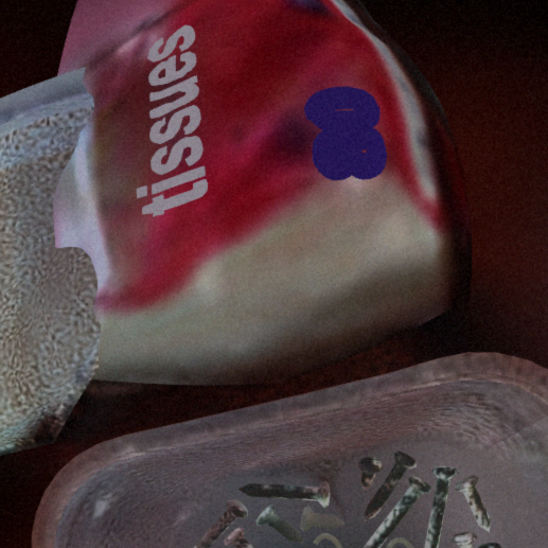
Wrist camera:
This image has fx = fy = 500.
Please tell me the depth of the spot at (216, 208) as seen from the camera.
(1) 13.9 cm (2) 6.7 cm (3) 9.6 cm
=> 3
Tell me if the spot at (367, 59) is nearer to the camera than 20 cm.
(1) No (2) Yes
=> 2
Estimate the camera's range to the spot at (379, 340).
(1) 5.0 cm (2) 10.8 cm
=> 2
